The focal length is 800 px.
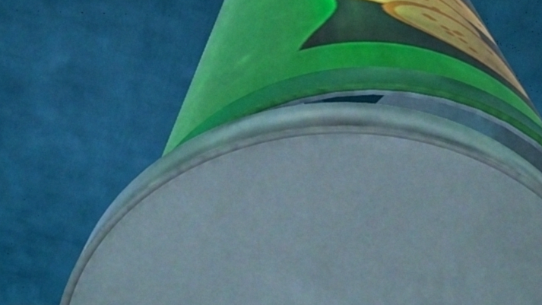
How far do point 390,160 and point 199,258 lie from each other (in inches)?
0.96

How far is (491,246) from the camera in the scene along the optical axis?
0.291 feet

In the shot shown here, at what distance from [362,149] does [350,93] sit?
11 mm

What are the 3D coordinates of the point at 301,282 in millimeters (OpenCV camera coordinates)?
(4, 15, 92)

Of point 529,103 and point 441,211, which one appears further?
point 529,103

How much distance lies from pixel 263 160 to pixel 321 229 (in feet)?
0.035

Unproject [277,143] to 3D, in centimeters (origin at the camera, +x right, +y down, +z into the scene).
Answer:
(0.1, -0.1, 8.5)

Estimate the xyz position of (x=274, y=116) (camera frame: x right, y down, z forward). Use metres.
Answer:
(0.000, -0.004, 0.087)

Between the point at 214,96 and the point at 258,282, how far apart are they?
30 millimetres

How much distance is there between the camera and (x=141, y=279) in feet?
0.306

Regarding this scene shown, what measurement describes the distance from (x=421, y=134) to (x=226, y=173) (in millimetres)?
21

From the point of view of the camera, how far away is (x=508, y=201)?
8.6cm

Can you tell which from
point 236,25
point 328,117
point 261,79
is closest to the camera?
point 328,117

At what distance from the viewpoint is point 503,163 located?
0.084 meters

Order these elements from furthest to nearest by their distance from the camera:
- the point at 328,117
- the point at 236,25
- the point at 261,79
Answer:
1. the point at 236,25
2. the point at 261,79
3. the point at 328,117

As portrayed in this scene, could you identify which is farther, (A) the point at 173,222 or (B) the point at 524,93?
(B) the point at 524,93

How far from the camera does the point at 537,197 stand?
0.086 metres

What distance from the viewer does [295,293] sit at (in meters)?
0.093

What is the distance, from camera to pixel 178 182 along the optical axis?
0.286 ft

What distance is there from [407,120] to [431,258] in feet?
0.054

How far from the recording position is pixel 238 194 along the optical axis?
0.287 ft

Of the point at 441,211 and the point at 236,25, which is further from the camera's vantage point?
the point at 236,25

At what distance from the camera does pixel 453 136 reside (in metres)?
0.084
